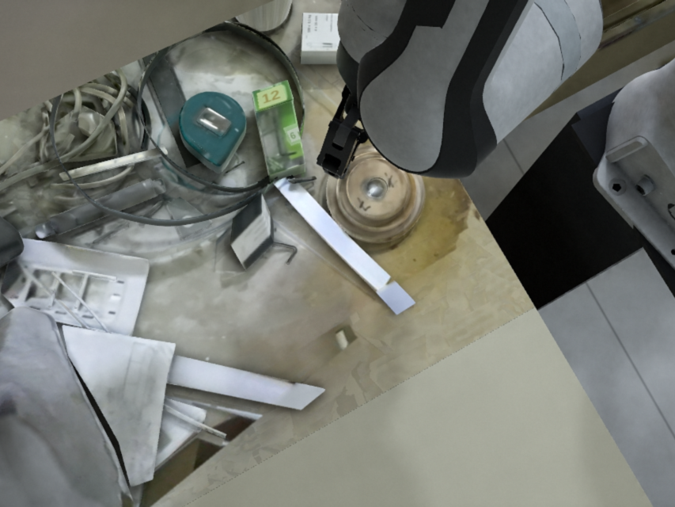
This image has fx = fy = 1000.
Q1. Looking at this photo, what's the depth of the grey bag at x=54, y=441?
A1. About 871 millimetres from the camera.

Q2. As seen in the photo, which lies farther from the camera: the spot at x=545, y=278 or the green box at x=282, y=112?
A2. The spot at x=545, y=278, by depth.

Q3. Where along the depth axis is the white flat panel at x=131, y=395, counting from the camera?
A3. The white flat panel at x=131, y=395 sits about 904 millimetres away.

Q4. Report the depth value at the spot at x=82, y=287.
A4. The spot at x=82, y=287 sits about 935 millimetres away.

